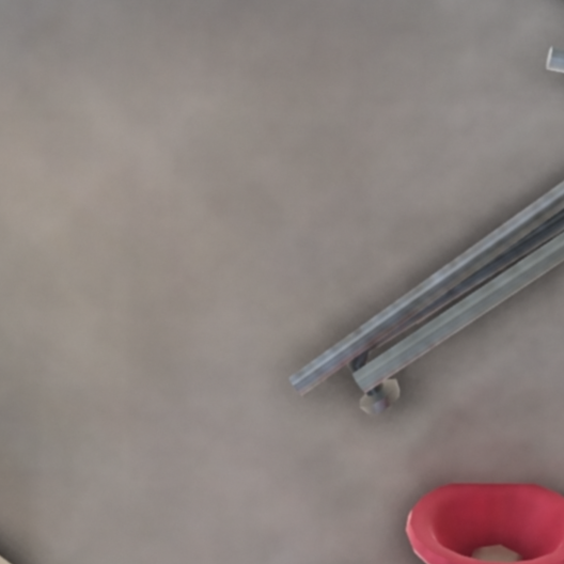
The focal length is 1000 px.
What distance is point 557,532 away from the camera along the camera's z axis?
0.406 ft

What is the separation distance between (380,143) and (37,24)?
0.163 feet

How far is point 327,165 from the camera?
137 mm

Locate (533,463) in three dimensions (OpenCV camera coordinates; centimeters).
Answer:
(3.4, 2.4, 13.2)

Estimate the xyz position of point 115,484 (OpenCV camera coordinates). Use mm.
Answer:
(-23, 28, 138)

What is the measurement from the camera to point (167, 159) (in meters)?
0.140

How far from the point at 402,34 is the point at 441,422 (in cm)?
5.3

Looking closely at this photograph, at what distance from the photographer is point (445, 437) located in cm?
13.3

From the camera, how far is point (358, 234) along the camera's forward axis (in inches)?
5.35

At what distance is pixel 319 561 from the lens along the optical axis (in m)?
0.135

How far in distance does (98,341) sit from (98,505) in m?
0.023

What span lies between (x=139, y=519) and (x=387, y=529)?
3.4cm

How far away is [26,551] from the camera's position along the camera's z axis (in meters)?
0.140

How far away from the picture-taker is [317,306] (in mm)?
136
